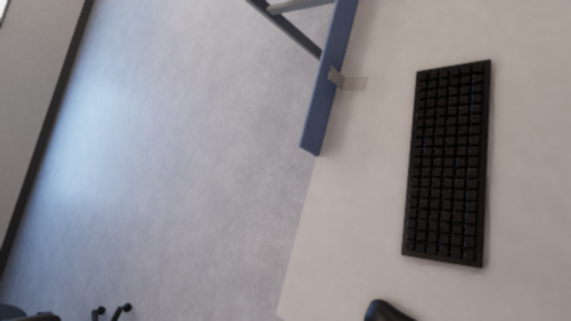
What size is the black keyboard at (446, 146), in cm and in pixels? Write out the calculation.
Real size: about 35.7 cm
Edge pixels: (442, 261), (450, 65)
Size in pixels = sqrt((450 - 442)^2 + (261 - 65)^2) = 196 px
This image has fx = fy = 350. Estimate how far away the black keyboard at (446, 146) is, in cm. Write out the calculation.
Distance from the camera = focal length * real size / size in pixels = 350 * 35.7 / 196 = 63.8 cm
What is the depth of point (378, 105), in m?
0.749
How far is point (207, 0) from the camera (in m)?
2.765
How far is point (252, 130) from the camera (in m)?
2.069
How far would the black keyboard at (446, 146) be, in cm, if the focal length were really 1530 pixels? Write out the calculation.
Distance from the camera = focal length * real size / size in pixels = 1530 * 35.7 / 196 = 278.7 cm
